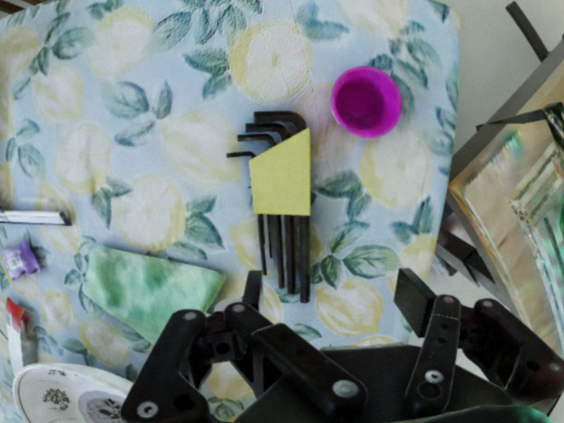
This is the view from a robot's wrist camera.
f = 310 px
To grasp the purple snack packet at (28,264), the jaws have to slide left.
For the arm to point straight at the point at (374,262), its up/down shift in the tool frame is 40 mm down.
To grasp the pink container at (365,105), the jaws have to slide right.
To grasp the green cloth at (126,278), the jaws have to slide left.
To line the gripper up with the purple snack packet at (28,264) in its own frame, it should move 335 mm left and 43 mm down.
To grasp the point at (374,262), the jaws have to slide right.
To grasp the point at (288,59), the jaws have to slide left.
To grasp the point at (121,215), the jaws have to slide left.
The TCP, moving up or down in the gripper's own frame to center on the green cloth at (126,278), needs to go 53 mm down.
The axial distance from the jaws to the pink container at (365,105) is 117 mm.
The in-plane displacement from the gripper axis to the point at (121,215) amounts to 188 mm left and 11 mm up.
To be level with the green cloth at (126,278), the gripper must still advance 110 mm.
